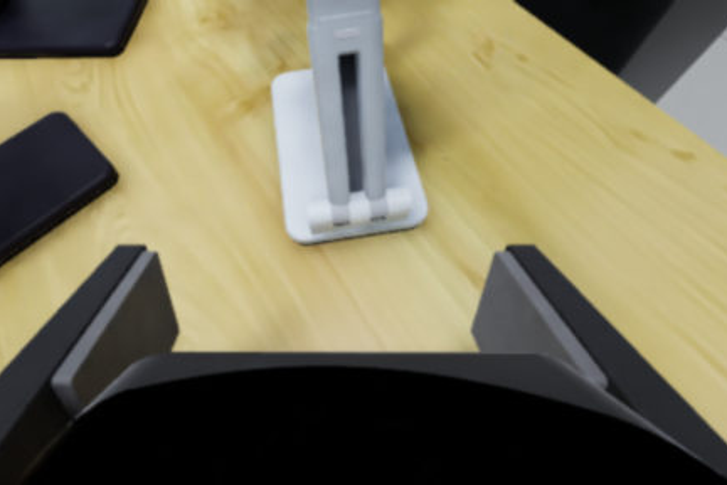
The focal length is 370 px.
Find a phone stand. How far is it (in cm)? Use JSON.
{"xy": [329, 147], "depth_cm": 13.8}
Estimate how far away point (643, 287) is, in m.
0.153
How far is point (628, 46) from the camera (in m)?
0.273
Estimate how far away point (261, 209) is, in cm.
18.5
